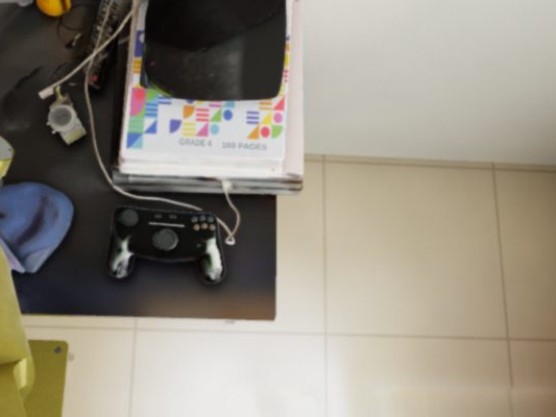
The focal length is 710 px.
The black game controller at 159,236 or pixel 62,401, farther from camera?
pixel 62,401

Estimate how far from the lens the school book at 275,168 is.
96.6 cm

pixel 100,242 or pixel 242,365 nearer to camera
pixel 100,242

How far apart, point to point, are the school book at 275,168 and the black game controller at 159,236?
18.2 cm

Where along the depth axis is pixel 16,255, counting from the camera?
96.2 cm

Next, the distance between pixel 65,191 and pixel 16,255.
11.5 cm

Is it pixel 109,400 or pixel 65,191 that's farther from the camera?
pixel 109,400

Depth to pixel 212,11, please.
96.5 cm

